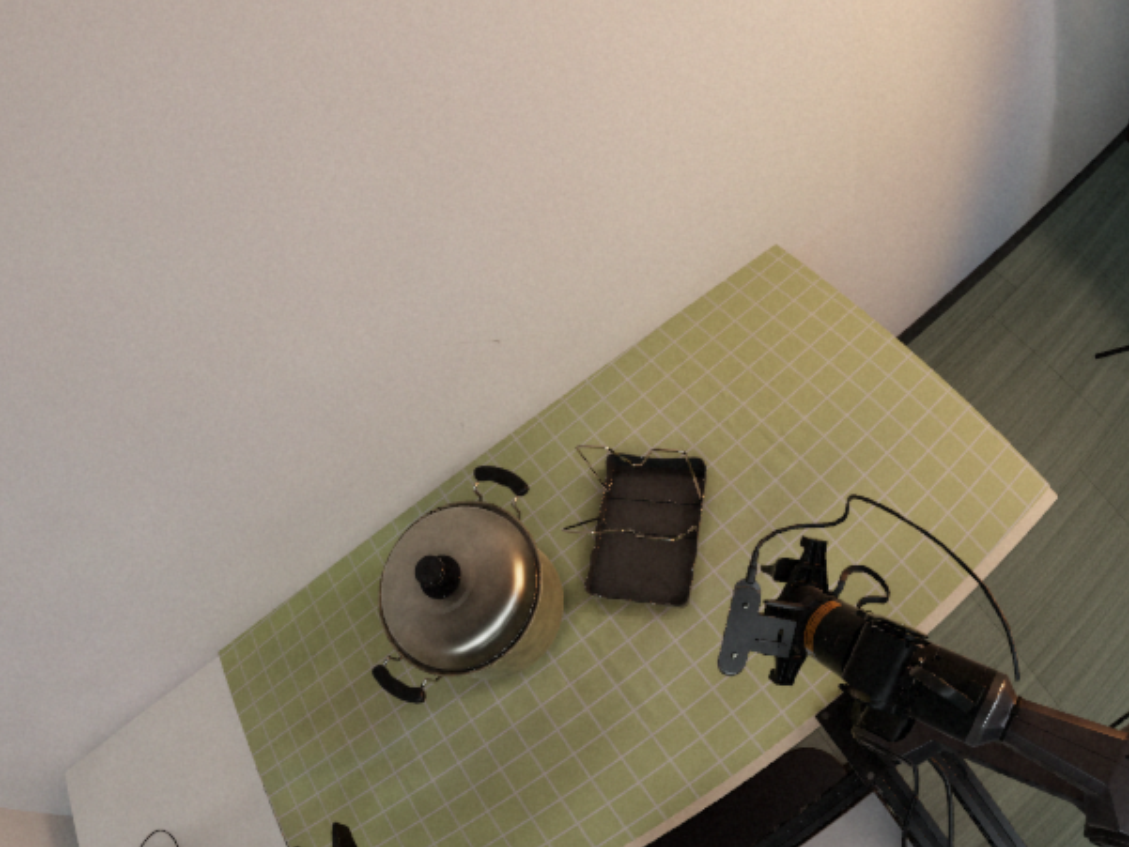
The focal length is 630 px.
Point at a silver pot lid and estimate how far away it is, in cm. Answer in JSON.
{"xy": [464, 609], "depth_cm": 70.4}
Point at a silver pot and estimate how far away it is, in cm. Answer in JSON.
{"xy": [517, 662], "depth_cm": 76.7}
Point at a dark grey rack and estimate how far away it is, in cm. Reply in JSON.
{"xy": [645, 489], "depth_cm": 86.5}
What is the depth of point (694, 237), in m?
0.864
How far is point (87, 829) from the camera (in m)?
0.956
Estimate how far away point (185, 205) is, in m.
0.491
